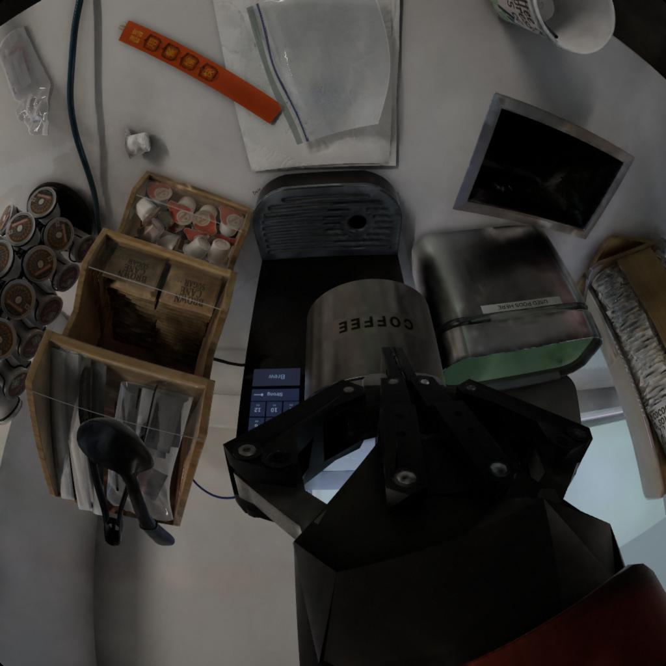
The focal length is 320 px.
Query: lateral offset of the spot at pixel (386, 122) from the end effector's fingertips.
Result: 31 millimeters right
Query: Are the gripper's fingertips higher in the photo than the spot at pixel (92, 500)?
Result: yes
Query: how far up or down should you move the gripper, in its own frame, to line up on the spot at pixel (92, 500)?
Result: 197 millimeters down
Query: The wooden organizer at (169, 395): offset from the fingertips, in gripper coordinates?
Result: 172 millimeters left; 62 millimeters down; 61 millimeters forward
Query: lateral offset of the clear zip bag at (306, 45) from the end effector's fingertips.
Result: 58 millimeters left
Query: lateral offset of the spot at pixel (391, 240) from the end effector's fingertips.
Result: 49 millimeters right
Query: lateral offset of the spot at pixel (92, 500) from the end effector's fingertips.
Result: 307 millimeters left
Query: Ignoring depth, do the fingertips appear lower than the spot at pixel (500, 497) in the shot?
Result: no
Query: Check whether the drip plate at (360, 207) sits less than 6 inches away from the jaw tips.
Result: no
